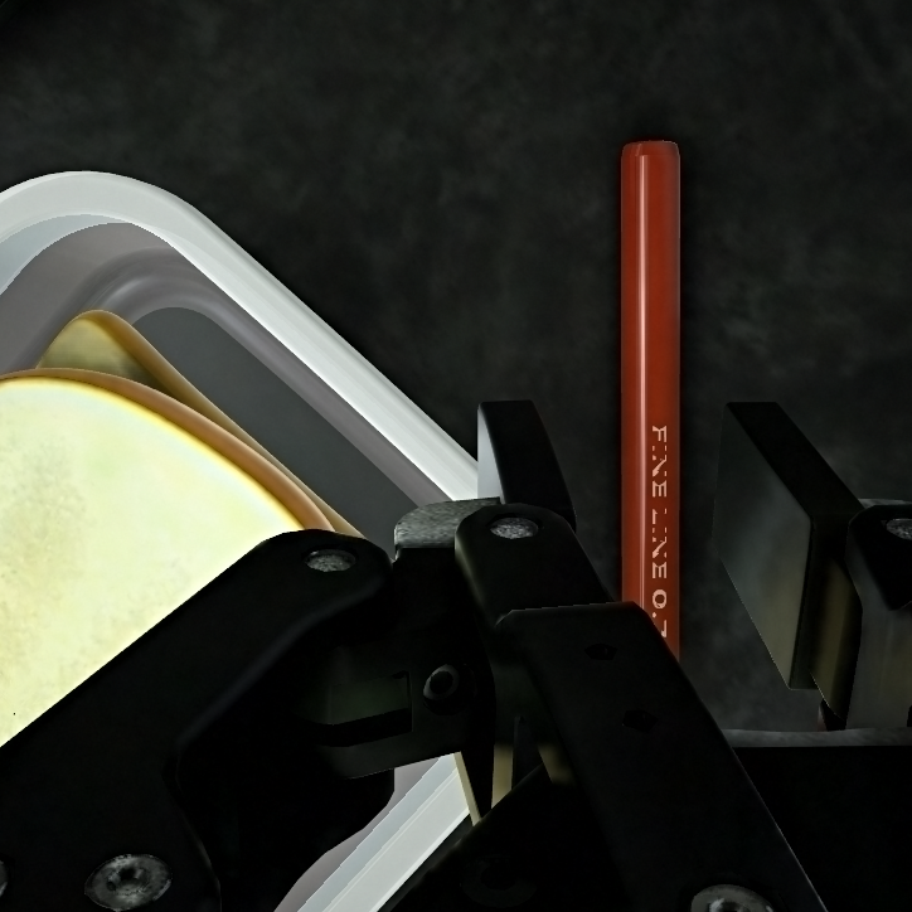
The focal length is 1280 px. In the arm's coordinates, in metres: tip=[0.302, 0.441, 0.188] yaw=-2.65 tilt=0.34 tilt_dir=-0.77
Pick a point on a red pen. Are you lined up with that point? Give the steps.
Red pen: at (644, 266)
Going straight down, the gripper lands at: (586, 418)
Offset right in the image: about 0.011 m
Offset up in the image: about 0.031 m
Image right, in the arm's axes = (cos(yaw), sin(yaw)) = (cos(-2.65), sin(-2.65)) = (-0.882, -0.472)
Image up, in the arm's axes = (-sin(yaw), cos(yaw)) = (0.472, -0.882)
Move = offset right * image right + offset up * image up = 0.011 * (-0.882, -0.472) + 0.031 * (0.472, -0.882) = (0.005, -0.033) m
Target = tip + move = (0.302, 0.441) + (0.005, -0.033) = (0.307, 0.408) m
Distance to move = sqrt(0.005^2 + (-0.033)^2) = 0.033 m
Lined up (within 0.02 m)? 0.033 >= 0.02, so no
